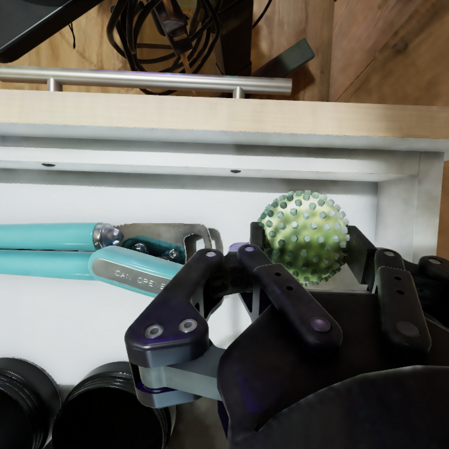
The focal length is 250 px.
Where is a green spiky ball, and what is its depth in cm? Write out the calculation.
Location: (311, 244)
Opposite edges: (268, 204), (344, 263)
Span in pixels = sqrt((344 - 268)^2 + (263 - 204)^2) = 96 px
Physical span ≈ 6.2 cm
Distance = focal length * physical span / span in pixels = 250 * 6.2 / 96 = 16.1 cm
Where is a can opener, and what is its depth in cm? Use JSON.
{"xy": [130, 262], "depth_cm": 17.4}
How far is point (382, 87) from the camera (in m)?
0.49
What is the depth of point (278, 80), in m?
0.17
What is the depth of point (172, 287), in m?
0.09
